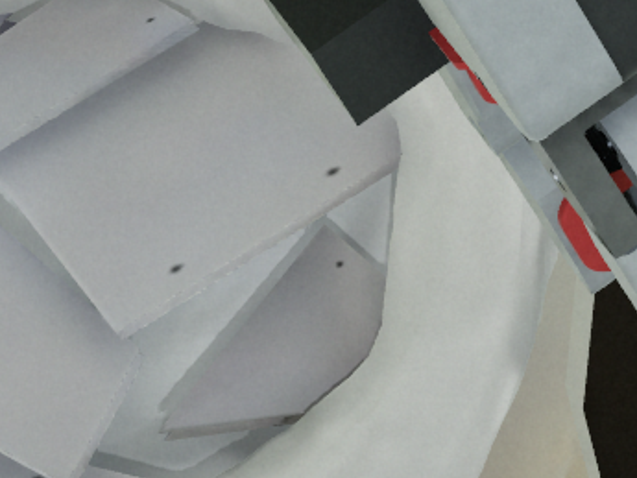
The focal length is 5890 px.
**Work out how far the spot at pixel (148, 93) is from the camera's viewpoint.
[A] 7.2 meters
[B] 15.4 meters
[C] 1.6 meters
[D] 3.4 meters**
[C]

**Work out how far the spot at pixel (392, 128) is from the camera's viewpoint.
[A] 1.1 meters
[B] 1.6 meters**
[B]

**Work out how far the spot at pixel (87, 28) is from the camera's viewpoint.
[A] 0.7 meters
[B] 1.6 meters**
[B]

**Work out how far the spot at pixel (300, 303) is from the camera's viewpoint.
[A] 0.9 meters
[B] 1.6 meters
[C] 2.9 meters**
[B]

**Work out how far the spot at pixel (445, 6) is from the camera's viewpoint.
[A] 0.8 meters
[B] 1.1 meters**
[B]

